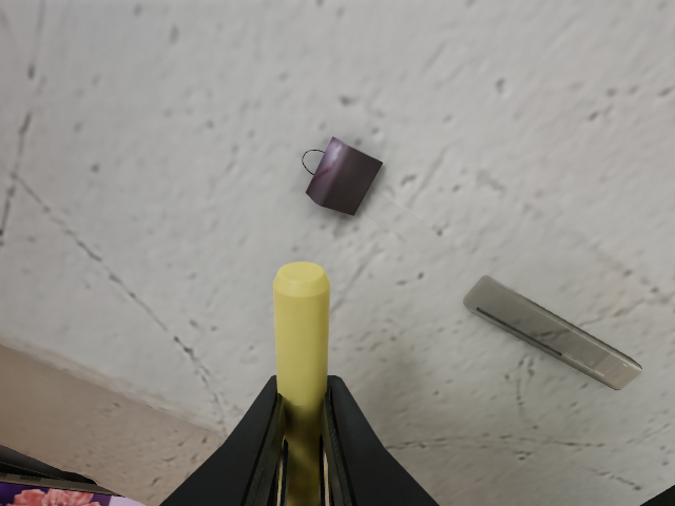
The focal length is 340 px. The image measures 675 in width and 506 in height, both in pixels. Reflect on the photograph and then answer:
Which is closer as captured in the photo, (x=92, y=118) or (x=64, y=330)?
(x=92, y=118)

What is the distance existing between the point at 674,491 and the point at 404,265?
1898 mm

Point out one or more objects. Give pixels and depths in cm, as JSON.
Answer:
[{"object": "small dark block", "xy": [343, 170], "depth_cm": 9.9}, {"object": "translucent grey bar", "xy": [602, 362], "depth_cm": 13.4}]

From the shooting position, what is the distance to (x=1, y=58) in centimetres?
9.1

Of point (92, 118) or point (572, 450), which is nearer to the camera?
point (92, 118)

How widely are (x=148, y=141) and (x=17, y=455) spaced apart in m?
0.26

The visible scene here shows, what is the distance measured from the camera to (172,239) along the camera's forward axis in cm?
11.5

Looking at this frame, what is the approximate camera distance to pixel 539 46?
100 millimetres

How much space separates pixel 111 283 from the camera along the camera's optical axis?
0.395ft

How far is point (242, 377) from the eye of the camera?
140mm

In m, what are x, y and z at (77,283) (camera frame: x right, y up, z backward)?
(-0.097, -0.011, -0.120)

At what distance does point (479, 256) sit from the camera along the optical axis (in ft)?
0.41

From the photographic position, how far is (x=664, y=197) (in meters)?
0.12

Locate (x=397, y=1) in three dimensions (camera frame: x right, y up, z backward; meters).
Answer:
(0.016, 0.068, -0.093)

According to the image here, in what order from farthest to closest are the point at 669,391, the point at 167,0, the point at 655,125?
the point at 669,391 → the point at 655,125 → the point at 167,0

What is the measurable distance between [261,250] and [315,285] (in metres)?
0.05

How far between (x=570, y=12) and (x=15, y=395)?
28.4 centimetres

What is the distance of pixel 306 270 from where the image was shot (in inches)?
2.92
